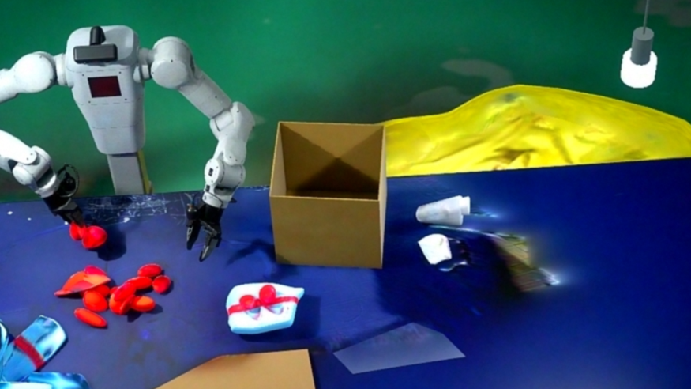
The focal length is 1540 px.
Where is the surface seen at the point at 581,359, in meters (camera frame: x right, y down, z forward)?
(0.665, 0.464, 4.345)

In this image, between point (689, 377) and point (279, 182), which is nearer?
point (689, 377)

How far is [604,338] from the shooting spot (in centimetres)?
439.2

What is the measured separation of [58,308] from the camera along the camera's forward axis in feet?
14.895

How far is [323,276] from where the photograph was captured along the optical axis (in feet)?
15.037

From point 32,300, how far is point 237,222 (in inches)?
26.10

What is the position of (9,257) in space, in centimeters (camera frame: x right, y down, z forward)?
(-102.7, 19.1, 468.2)

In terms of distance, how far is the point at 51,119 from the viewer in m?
6.142

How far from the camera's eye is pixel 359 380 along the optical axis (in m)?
4.325

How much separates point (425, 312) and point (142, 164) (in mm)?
1058

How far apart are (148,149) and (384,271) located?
1725 mm

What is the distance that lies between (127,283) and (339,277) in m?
0.629

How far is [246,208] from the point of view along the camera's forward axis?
4.778 meters

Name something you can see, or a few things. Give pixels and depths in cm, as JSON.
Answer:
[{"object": "white tapered cylinder", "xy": [452, 213], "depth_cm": 464.1}, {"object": "brown cardboard box", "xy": [312, 220], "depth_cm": 445.8}]

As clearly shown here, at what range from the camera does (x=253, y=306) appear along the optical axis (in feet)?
14.448

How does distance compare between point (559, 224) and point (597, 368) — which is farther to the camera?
point (559, 224)

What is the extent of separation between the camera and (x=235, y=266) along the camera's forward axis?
4.623 meters

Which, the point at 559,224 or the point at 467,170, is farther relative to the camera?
the point at 467,170
